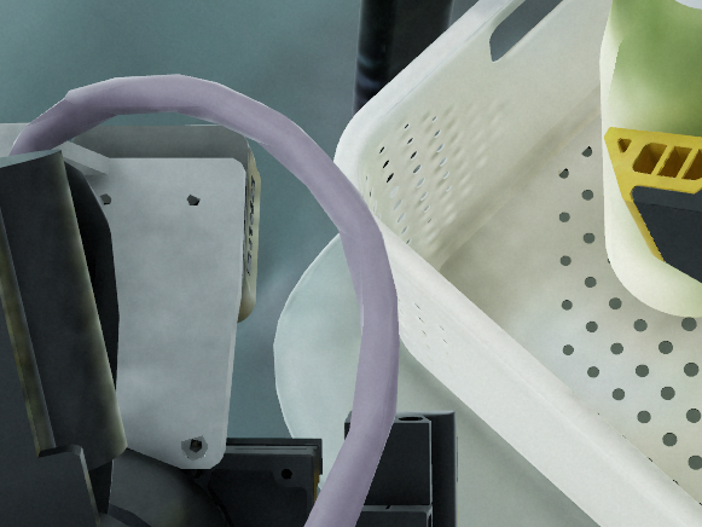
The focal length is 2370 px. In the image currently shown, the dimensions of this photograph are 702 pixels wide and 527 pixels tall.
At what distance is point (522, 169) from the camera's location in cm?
99.6

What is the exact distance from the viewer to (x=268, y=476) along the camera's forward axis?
535mm

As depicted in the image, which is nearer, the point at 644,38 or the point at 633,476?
the point at 644,38

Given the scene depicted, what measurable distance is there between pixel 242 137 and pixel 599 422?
29.7 centimetres

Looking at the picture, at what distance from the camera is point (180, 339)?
0.52 metres

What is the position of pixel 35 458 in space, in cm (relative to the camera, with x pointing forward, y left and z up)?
(41.0, 5.4, -3.4)

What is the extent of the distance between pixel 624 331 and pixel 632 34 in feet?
0.95

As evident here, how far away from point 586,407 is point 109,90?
1.241 feet

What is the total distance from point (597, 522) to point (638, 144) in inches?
9.69

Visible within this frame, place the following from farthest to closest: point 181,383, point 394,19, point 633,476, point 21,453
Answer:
1. point 394,19
2. point 633,476
3. point 181,383
4. point 21,453

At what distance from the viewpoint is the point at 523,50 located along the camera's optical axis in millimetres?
917

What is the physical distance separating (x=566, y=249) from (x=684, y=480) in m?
0.11

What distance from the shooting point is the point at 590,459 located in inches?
33.91

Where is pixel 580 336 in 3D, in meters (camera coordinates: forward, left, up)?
(0.970, -0.094, -0.030)

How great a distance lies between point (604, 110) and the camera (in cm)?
74.9

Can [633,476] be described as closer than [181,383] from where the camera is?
No

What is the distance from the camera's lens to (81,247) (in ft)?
1.48

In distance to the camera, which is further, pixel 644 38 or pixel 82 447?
pixel 644 38

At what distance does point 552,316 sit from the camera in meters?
0.97

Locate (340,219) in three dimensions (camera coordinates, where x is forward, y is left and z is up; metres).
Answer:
(0.397, 0.002, 0.007)

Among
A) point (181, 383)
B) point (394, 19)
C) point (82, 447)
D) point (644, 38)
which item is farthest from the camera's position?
point (394, 19)

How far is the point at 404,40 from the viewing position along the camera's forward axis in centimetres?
94.0

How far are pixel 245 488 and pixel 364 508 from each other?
0.03 metres
